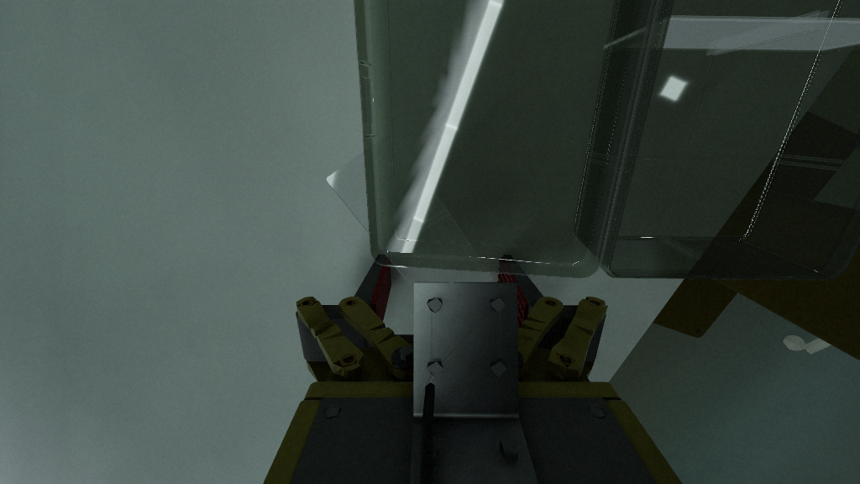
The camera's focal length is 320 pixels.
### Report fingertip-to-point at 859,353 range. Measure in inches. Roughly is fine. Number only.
17

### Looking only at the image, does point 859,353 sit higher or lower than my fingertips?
lower

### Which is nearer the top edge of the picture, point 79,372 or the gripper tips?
the gripper tips

